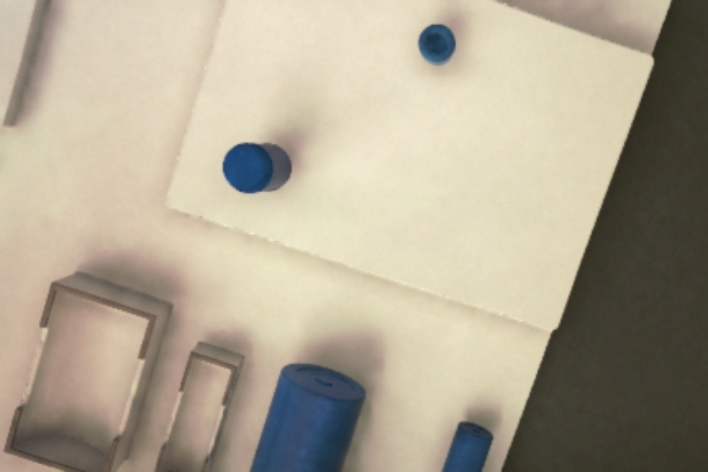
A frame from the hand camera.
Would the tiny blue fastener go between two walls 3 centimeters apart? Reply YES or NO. YES.
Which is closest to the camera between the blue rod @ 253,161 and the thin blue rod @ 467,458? The blue rod.
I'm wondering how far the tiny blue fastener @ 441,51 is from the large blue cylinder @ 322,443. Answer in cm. 14.2 centimeters.
